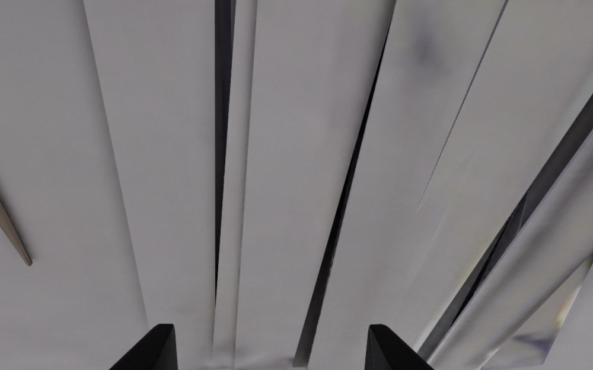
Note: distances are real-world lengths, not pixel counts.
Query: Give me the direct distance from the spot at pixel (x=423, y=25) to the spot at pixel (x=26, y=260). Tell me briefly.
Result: roughly 202 millimeters
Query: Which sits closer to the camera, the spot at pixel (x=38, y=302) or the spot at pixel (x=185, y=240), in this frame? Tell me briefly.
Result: The spot at pixel (x=185, y=240), by the look of it.
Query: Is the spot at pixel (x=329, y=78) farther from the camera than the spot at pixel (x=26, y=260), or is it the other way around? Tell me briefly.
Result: The spot at pixel (x=26, y=260).
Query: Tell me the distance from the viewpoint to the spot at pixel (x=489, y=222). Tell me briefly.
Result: It's about 207 millimeters away.
